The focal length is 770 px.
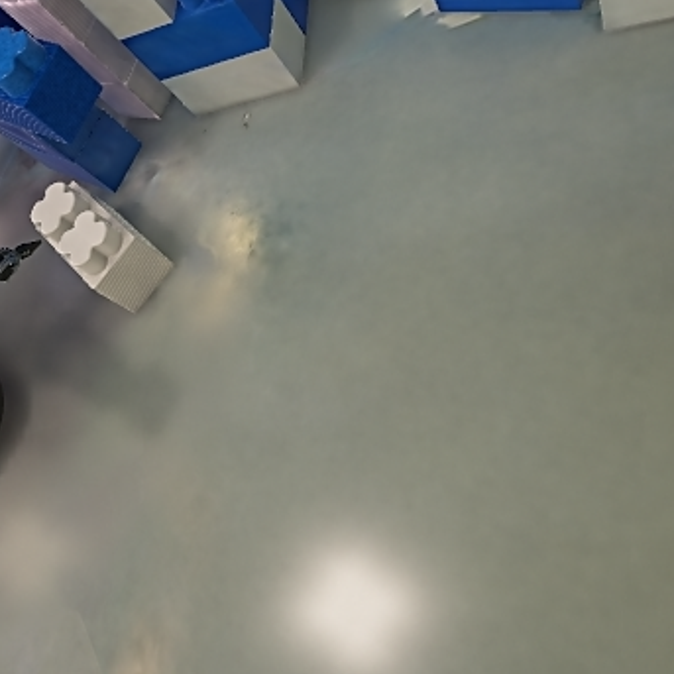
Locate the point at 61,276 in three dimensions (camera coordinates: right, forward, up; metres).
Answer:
(-0.713, 1.941, 0.158)

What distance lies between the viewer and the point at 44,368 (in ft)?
6.090

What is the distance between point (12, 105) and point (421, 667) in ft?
4.300

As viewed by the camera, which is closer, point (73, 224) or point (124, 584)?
point (124, 584)

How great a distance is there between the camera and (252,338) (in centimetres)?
162.9

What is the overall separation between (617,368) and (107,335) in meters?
1.116

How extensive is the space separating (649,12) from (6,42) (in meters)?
1.225

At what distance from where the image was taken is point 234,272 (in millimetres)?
1709

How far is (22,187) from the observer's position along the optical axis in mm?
2134

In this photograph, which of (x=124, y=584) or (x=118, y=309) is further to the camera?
(x=118, y=309)

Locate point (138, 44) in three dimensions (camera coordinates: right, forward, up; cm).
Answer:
(-44.1, 167.7, 65.0)

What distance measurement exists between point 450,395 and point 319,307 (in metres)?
0.338

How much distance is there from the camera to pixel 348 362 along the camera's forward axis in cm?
151.7

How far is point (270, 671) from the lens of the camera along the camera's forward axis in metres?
1.373

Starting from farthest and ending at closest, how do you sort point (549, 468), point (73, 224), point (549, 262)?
1. point (73, 224)
2. point (549, 262)
3. point (549, 468)

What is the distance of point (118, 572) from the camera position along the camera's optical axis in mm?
1569

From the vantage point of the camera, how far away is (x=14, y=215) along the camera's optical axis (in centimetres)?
210.7
